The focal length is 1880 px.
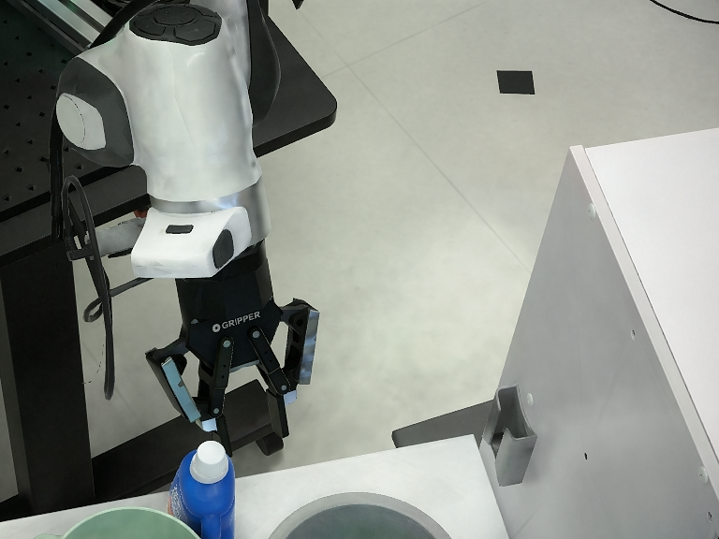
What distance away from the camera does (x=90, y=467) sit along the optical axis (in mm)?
2280

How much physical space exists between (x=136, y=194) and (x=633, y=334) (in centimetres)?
76.7

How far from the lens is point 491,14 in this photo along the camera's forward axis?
9.856ft

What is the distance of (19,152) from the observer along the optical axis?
1.800 metres

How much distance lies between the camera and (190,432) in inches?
95.25

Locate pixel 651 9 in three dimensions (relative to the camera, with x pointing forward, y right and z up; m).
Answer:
(3.039, 0.473, 0.421)

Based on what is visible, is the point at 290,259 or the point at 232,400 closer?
the point at 232,400

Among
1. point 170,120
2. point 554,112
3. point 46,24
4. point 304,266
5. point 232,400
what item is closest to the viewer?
point 170,120

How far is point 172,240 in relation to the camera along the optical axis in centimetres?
136.9

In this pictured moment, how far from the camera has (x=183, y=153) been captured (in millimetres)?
1371

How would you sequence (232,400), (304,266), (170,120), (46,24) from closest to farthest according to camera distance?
1. (170,120)
2. (46,24)
3. (232,400)
4. (304,266)

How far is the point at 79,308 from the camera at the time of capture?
2.609 metres

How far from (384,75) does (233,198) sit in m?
1.545

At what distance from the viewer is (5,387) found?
2.121 meters

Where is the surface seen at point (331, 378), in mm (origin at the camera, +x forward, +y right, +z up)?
(2575, -38, -150)

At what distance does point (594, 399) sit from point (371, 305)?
56.72 inches

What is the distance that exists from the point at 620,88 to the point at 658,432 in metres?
1.866

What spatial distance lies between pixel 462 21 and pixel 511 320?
578mm

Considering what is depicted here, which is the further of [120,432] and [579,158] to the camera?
[120,432]

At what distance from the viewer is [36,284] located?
194.5 cm

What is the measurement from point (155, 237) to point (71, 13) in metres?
0.551

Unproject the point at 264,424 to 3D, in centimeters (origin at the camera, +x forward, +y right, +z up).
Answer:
(243.7, -12.3, -20.1)

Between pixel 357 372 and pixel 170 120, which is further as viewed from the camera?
pixel 357 372
